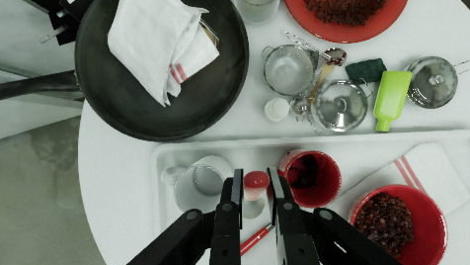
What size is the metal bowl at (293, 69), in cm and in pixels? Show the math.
Real size ≈ 9.5 cm
Opposite edges: (263, 75), (314, 70)
Size in the image = √((314 − 263)² + (75 − 70)²) = 51 px
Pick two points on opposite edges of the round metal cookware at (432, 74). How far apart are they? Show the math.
Real size ≈ 9.3 cm
Opposite edges: (432, 56), (432, 105)
Size in the image = 105 − 56 = 49 px
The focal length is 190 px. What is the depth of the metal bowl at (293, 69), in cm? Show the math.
Distance = focal length × real size ÷ size in the image = 190 × 9.5 ÷ 51 = 35.4 cm
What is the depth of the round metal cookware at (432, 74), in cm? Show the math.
Distance = focal length × real size ÷ size in the image = 190 × 9.3 ÷ 49 = 36.1 cm
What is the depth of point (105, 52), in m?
0.376
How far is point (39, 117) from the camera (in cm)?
97.2
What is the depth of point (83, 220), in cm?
111.0
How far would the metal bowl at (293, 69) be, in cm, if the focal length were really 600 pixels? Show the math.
Distance = focal length × real size ÷ size in the image = 600 × 9.5 ÷ 51 = 111.8 cm
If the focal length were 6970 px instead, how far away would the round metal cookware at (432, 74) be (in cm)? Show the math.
Distance = focal length × real size ÷ size in the image = 6970 × 9.3 ÷ 49 = 1322.9 cm
